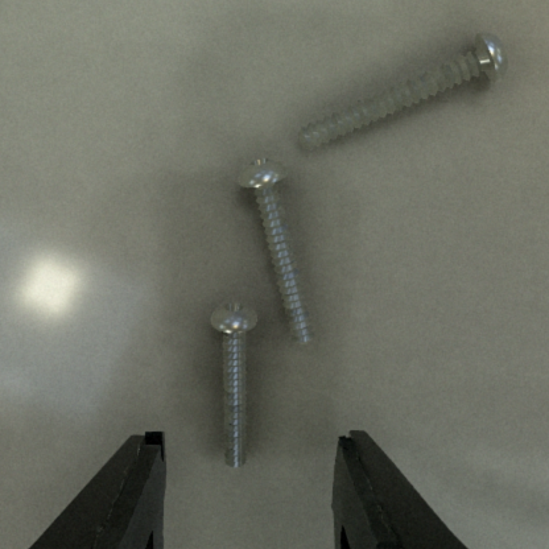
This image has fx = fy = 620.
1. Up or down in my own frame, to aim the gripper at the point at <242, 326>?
up
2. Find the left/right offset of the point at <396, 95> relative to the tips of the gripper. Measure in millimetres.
right 23
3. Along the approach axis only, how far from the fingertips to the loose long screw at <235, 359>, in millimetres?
15
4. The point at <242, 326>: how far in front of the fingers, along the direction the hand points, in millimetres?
14
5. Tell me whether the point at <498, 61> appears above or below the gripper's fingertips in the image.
above
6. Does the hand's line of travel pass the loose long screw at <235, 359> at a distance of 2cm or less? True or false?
true
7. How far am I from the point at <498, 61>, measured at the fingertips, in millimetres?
73
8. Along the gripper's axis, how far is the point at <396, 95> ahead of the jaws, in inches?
0.9
